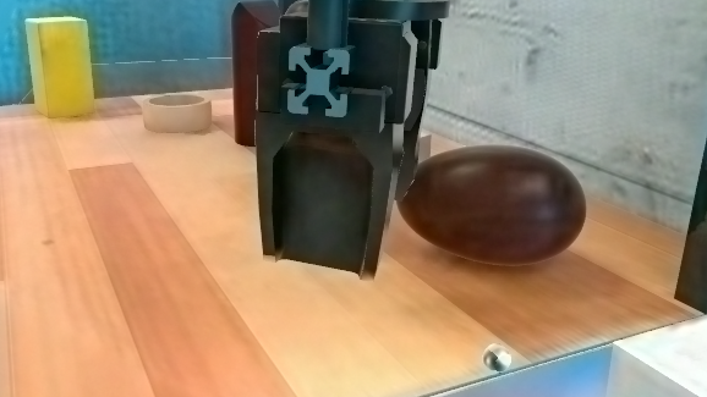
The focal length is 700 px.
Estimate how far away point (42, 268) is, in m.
0.231
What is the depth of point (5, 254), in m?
0.241
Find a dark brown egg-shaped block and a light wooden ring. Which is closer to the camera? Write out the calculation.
Dark brown egg-shaped block: pixel (513, 220), depth ≈ 21.1 cm
Light wooden ring: pixel (192, 110), depth ≈ 40.2 cm
Comparison: 21.1 < 40.2
Closer: dark brown egg-shaped block
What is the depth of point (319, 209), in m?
0.139
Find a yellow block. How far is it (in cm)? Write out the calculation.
Location: (65, 93)
Endpoints: (55, 17), (65, 117)
Apparent size = √((65 − 55)² + (117 − 17)²) = 100 px
Physical size ≈ 6.1 cm
Distance from the camera = focal length × physical size ÷ apparent size = 700 × 6.1 ÷ 100 = 42.7 cm
